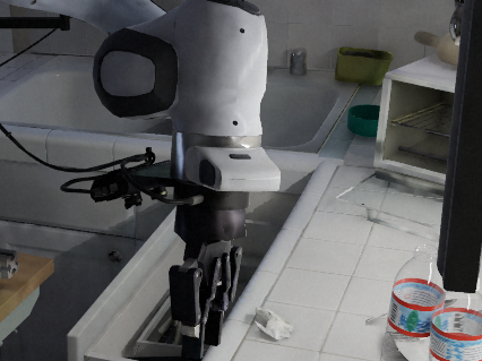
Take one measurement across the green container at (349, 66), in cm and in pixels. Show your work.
Physical size ≈ 12.5 cm
Opposite edges: (336, 63), (389, 69)
Apparent size = √((389 - 336)² + (69 - 63)²) = 53 px
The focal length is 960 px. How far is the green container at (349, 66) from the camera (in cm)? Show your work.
Distance = focal length × physical size / apparent size = 960 × 12.5 / 53 = 226.4 cm
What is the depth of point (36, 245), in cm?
222.7
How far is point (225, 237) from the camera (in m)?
0.943
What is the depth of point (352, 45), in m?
2.389
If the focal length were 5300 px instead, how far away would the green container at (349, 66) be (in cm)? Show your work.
Distance = focal length × physical size / apparent size = 5300 × 12.5 / 53 = 1250.0 cm
